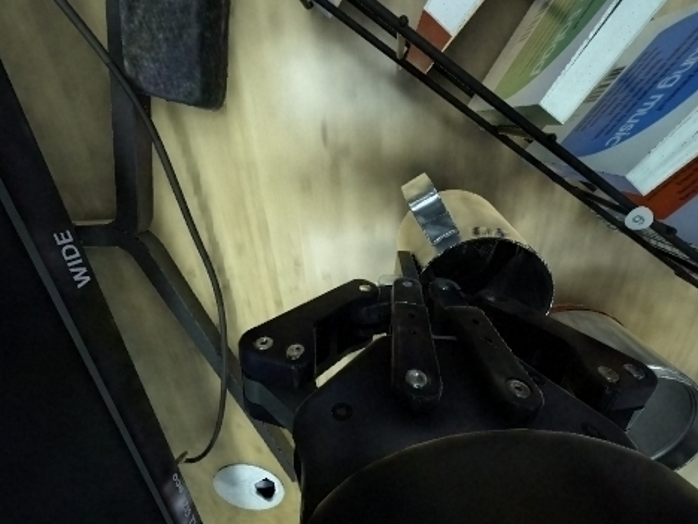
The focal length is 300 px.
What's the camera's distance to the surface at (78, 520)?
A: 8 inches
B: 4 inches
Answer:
A
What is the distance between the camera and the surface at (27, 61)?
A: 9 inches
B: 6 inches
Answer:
A
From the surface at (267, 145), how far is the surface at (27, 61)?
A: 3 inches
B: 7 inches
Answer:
B
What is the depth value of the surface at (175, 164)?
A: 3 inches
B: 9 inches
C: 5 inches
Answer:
B
